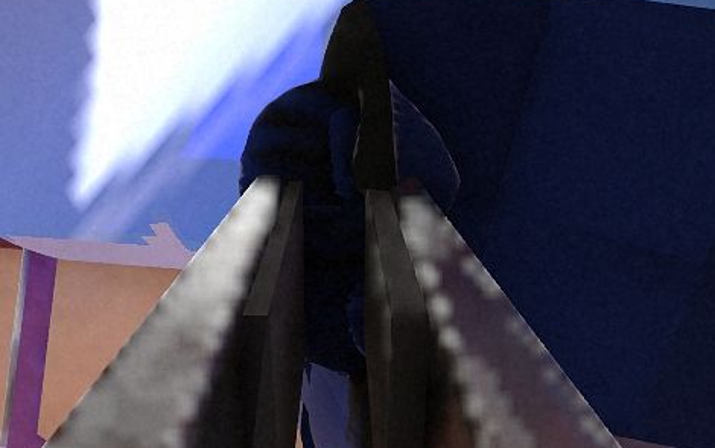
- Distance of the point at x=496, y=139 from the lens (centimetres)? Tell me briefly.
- The camera is 9.6cm from the point at x=496, y=139.
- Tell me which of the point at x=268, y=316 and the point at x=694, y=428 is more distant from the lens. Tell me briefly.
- I'd go with the point at x=694, y=428.
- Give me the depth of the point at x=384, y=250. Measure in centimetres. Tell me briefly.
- Maybe 5.3cm.
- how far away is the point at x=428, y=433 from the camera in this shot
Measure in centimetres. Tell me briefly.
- The depth is 4.2cm.
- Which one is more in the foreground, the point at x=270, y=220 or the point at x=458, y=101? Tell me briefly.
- The point at x=270, y=220.
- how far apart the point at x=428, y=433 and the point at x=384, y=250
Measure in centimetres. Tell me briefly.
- roughly 1.8cm
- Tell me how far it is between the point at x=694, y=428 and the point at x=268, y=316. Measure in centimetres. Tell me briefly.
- That's roughly 10.0cm.
